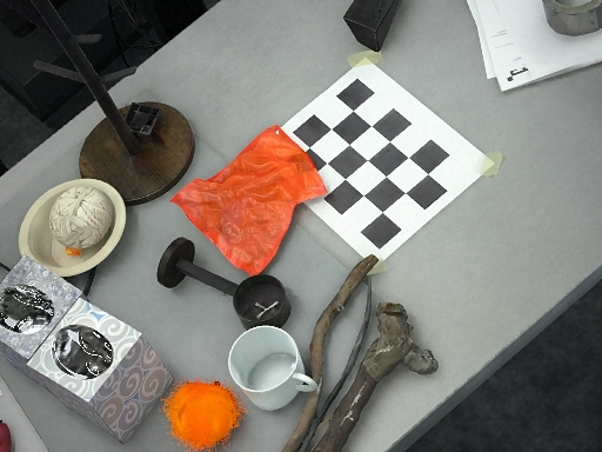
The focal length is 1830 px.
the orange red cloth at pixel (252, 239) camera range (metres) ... 2.45
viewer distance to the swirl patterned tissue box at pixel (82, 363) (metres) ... 2.28
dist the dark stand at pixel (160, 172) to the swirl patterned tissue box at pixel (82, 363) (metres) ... 0.38
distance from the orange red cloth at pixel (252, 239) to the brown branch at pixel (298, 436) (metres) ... 0.31
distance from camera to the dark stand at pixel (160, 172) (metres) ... 2.56
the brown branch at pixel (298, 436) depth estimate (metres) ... 2.27
